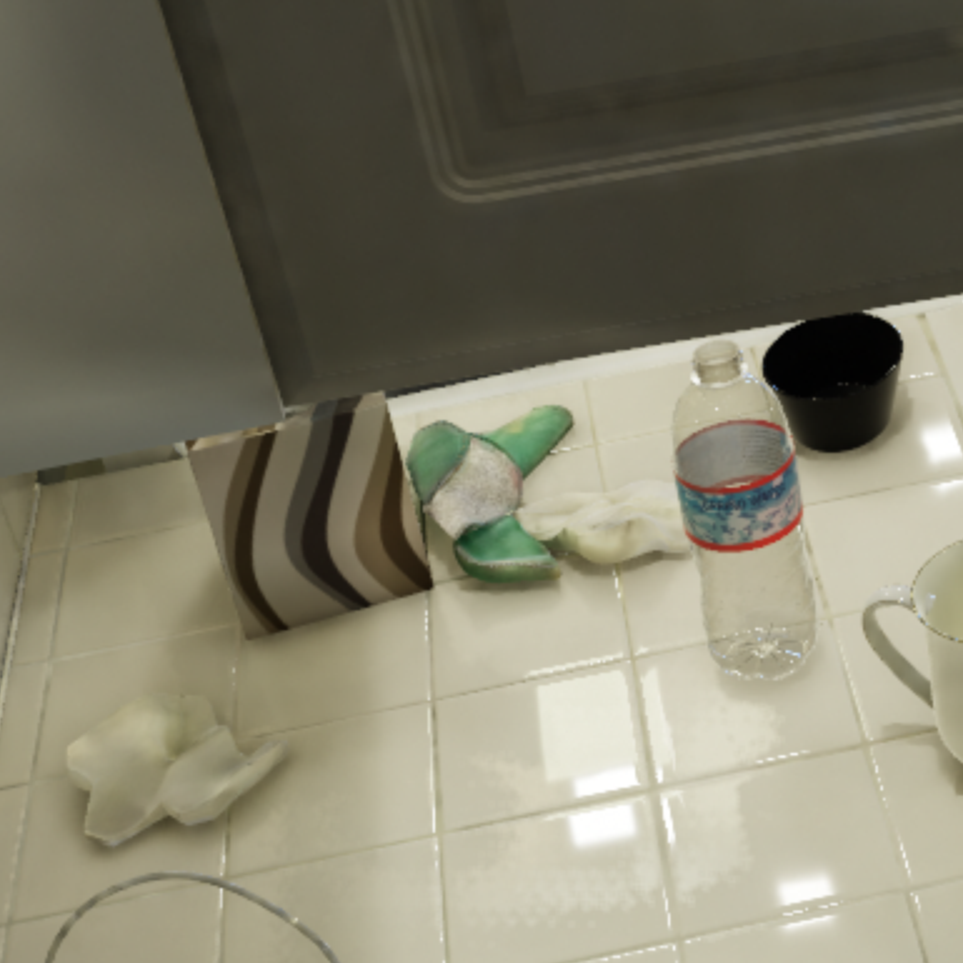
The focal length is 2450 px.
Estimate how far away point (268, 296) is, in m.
0.702
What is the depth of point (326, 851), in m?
1.251
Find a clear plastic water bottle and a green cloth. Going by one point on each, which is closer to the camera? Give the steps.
Clear plastic water bottle: at (746, 428), depth ≈ 122.5 cm
Green cloth: at (451, 456), depth ≈ 148.2 cm
Compare the depths: 122.5 < 148.2
Closer: clear plastic water bottle
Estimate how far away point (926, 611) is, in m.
1.210
